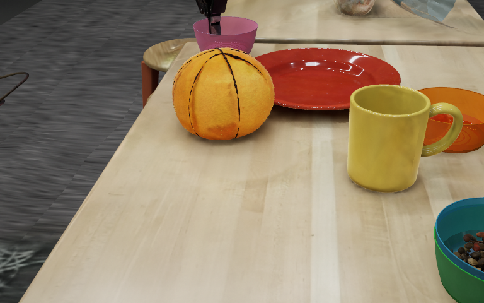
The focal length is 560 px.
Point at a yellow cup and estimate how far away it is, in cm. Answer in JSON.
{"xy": [396, 117], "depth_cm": 58.7}
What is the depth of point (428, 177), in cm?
66.7
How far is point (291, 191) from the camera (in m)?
0.647
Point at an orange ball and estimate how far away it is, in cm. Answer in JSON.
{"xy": [217, 79], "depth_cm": 71.2}
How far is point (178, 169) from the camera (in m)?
0.697
